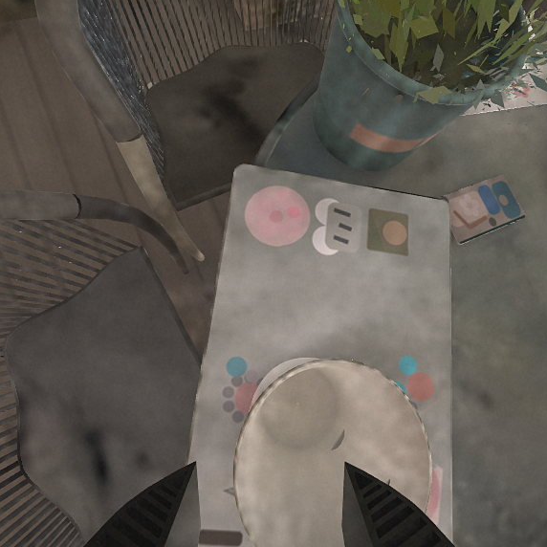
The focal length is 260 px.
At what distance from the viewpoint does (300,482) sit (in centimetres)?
16.5

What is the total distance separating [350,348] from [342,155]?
188mm

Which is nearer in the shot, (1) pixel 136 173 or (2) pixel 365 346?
(2) pixel 365 346

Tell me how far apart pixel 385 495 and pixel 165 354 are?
0.501m

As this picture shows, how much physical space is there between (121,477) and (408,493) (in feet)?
1.748

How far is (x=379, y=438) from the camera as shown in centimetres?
15.5

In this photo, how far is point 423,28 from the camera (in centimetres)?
14.2

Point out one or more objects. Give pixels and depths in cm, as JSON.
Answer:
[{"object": "green plant", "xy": [401, 31], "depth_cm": 13.7}, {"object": "chair", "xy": [129, 419], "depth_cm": 47.6}]

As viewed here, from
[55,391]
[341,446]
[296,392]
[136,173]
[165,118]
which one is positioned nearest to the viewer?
[341,446]

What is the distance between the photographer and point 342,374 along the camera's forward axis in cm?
17.6

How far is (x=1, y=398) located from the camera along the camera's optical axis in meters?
0.445

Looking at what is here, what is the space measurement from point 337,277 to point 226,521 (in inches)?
7.98

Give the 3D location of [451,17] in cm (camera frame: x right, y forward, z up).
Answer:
(11.3, 16.4, 16.2)

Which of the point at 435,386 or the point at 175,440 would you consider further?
the point at 175,440

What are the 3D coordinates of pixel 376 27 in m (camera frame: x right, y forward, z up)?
(0.062, 0.156, 0.149)

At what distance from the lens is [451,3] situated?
21.0cm

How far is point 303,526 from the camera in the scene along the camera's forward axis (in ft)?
0.434

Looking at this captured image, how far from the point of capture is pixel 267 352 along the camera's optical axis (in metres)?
0.214
